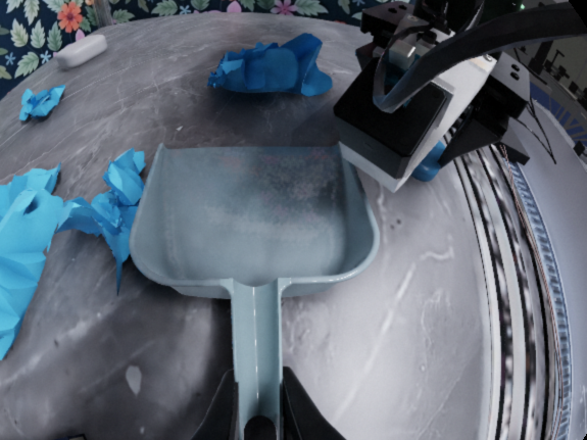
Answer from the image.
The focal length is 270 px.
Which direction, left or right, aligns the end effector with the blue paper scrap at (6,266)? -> Left
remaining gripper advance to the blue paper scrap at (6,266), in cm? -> 3.7 centimetres
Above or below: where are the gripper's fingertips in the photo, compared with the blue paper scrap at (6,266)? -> Below
